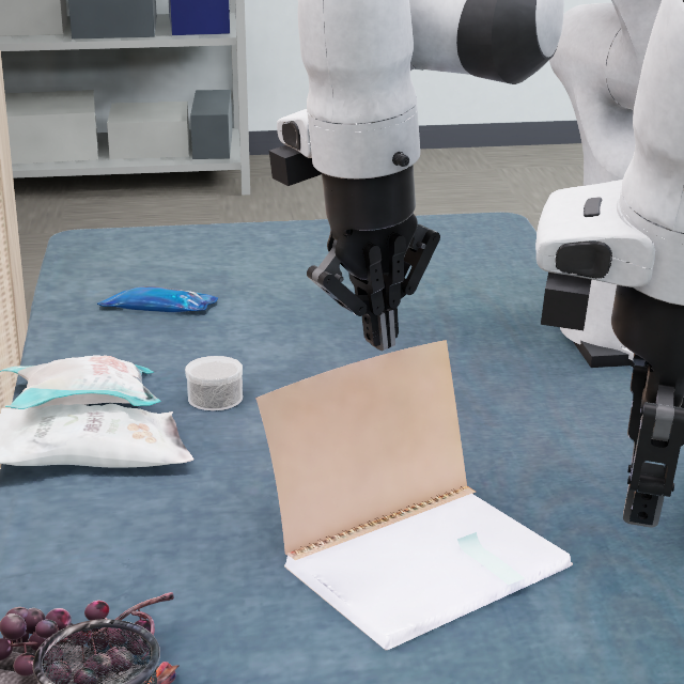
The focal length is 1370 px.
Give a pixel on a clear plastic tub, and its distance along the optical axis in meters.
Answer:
(218, 399), 1.497 meters

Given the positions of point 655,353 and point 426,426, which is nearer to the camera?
point 655,353

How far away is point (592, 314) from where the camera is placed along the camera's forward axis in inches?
64.01

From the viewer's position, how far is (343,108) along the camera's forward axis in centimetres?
104.9

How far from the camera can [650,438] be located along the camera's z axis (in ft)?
2.59

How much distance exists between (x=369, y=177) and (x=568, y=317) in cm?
32.9

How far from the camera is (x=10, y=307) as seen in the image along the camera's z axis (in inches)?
98.31

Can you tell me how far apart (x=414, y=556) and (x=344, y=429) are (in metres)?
0.13

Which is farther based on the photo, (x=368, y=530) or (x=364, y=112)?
(x=368, y=530)

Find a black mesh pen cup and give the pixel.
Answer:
(39,673)

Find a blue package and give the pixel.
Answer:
[199,301]

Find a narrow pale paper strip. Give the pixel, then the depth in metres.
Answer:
(507, 575), 1.183 metres

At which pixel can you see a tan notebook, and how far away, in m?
(397, 479), 1.278 m

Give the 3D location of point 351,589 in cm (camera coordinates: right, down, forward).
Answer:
(0.8, 21.2, 116.7)

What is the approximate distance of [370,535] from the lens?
1245 millimetres

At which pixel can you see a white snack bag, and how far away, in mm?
(115, 429), 1373 mm

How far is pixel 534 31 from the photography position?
1.04m

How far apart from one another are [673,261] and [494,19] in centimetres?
35.5

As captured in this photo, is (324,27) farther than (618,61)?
No

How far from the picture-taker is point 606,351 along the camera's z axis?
5.287ft

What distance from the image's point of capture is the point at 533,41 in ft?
3.44

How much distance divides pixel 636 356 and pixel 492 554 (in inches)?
16.05

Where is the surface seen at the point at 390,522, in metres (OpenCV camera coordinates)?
(0.045, 0.167, 1.264)
